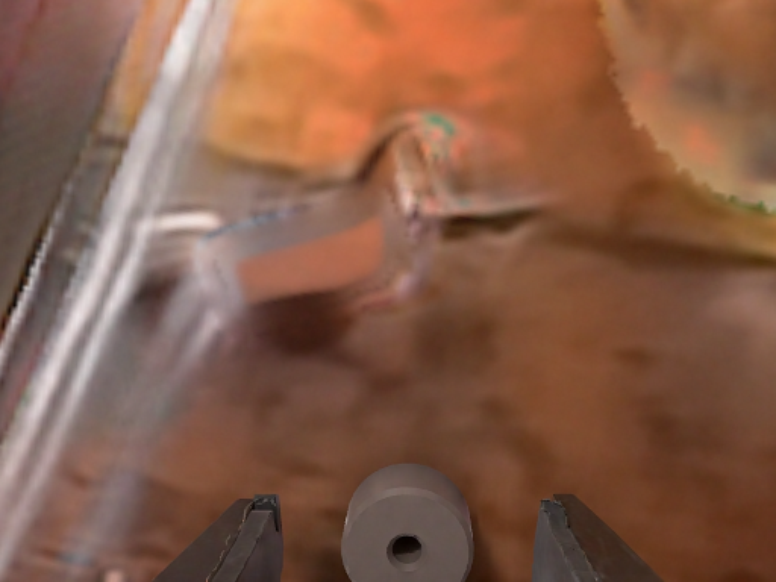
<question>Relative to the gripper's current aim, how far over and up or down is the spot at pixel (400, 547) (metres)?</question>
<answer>left by 0.001 m and down by 0.009 m</answer>
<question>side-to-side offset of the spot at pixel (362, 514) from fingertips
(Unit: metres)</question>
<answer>left by 0.006 m</answer>
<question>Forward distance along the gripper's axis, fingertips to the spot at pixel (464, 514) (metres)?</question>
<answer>0.007 m</answer>
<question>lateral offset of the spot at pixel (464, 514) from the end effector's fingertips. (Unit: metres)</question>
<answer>right by 0.008 m</answer>
